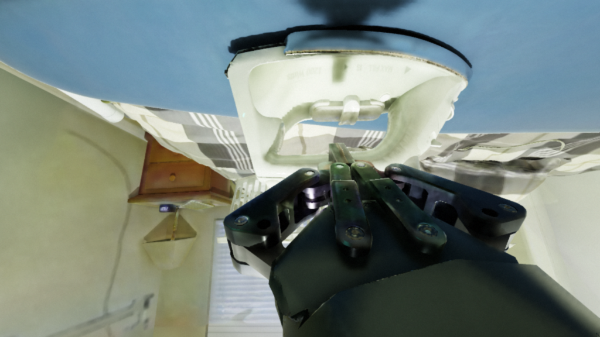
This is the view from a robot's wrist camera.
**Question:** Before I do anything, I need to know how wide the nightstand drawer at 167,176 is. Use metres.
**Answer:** Around 0.206 metres, I'd say.

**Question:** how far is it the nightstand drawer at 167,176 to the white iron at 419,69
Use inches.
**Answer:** I'd say 75.4 inches.

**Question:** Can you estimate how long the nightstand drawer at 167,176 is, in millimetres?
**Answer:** around 479 millimetres

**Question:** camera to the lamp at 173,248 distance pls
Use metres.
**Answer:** Estimated at 1.752 metres.

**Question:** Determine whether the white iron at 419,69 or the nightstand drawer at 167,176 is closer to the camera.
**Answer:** Should be the white iron.

